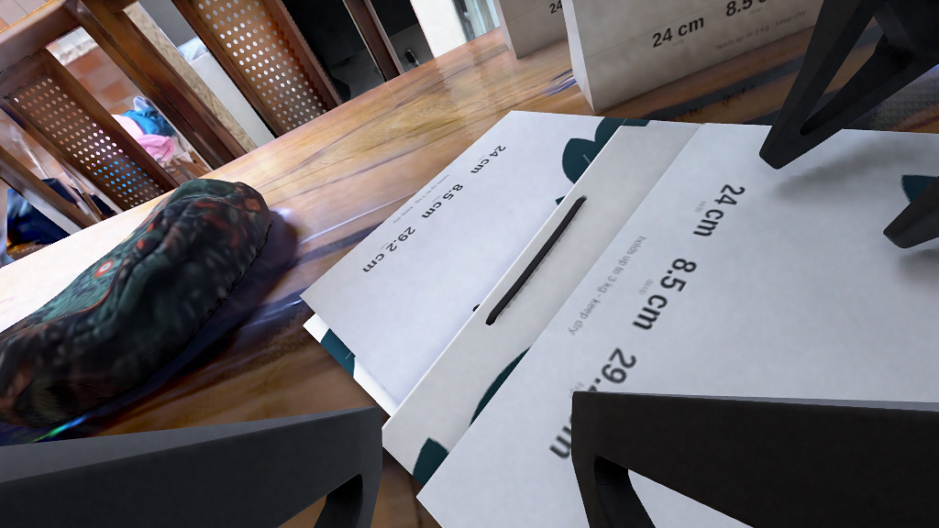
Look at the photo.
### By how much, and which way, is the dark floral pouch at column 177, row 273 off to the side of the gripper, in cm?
It's 22.3 cm to the left.

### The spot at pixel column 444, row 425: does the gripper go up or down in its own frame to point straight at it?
It's down.

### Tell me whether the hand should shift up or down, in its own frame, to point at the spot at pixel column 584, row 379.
It's down in the gripper's frame.

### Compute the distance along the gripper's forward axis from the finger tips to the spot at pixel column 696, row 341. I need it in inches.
2.5 in from the fingertips.

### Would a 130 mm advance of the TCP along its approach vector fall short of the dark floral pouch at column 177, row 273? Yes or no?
yes

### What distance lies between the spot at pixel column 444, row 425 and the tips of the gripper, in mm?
92 mm from the fingertips.

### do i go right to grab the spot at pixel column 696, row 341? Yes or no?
yes

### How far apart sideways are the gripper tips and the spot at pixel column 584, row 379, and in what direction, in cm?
My estimate is 4.3 cm to the right.

